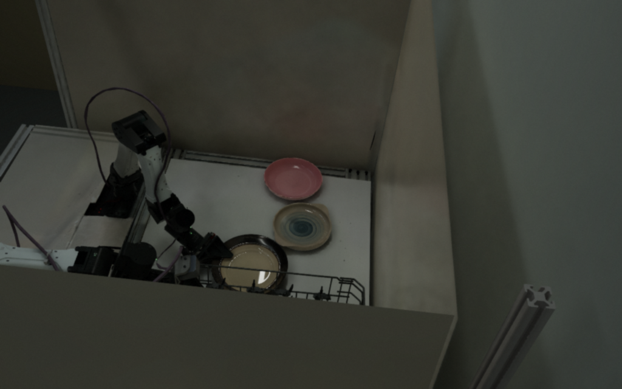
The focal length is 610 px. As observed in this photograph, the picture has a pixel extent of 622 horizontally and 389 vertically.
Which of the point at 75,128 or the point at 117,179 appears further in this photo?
the point at 75,128

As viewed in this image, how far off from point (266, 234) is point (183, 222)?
318 mm

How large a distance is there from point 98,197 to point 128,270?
817mm

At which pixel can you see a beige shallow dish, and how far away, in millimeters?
(313, 224), 1956 millimeters

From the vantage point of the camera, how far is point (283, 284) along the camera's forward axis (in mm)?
1796

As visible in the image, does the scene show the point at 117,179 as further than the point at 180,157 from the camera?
No

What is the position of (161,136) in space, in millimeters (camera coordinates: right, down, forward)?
(-404, -157, 1651)

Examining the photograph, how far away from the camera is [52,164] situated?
2.056 m

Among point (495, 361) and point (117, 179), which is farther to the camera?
point (117, 179)

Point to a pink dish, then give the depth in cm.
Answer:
(307, 177), 211.8 cm

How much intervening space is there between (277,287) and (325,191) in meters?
0.438

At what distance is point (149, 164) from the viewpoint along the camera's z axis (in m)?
1.662

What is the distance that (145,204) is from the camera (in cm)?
200.1

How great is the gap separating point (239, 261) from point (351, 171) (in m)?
0.577

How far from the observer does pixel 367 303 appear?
1770mm

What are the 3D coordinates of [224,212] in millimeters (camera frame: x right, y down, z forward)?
(-281, 58, 1978)

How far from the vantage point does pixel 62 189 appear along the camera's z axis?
1.979 metres

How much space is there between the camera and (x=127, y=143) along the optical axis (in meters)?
1.639

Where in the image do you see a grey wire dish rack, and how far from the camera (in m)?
(319, 296), 1.678 m

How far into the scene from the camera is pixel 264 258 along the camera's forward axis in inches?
72.51
